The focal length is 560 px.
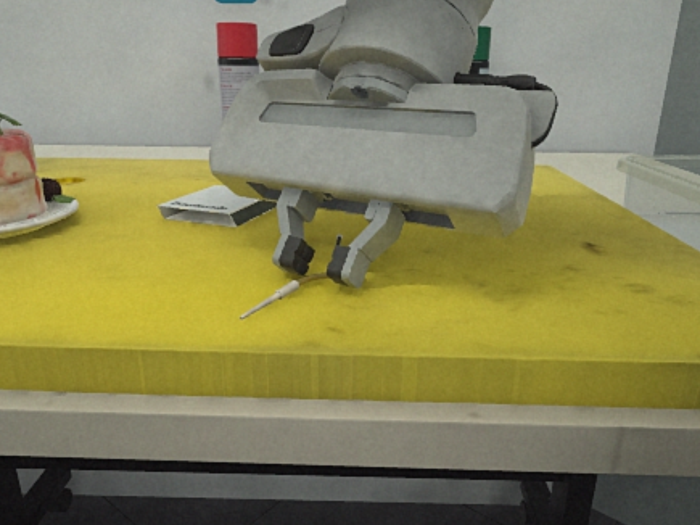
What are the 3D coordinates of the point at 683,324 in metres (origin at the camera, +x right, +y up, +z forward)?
(0.162, -0.030, 0.273)

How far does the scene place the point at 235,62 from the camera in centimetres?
85.0

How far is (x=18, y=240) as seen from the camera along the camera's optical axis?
1.284 feet

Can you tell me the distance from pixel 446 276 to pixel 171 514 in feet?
3.681

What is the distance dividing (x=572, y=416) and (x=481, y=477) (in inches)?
31.06

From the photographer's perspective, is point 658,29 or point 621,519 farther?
point 621,519

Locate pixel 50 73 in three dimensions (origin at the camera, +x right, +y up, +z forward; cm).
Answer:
(-51.4, 32.4, 96.8)

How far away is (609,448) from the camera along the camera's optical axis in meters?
0.238

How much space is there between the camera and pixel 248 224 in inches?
17.13

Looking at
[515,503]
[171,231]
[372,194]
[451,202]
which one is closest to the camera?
[451,202]

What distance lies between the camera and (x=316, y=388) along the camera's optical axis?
249mm

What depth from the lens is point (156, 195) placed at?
1.727 ft

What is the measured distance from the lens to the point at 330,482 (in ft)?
4.070

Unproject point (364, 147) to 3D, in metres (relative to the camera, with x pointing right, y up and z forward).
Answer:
(0.008, 0.064, 0.315)

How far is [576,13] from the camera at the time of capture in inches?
36.14

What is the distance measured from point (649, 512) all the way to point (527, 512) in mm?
245

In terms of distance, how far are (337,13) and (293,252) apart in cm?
14.5

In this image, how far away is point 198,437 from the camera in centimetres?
24.4

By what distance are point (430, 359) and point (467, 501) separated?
114.1 cm

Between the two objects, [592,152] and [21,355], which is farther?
[592,152]

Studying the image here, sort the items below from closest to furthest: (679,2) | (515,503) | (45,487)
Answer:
(679,2)
(45,487)
(515,503)

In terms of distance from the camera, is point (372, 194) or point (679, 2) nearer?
point (372, 194)

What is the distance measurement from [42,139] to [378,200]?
36.14 inches
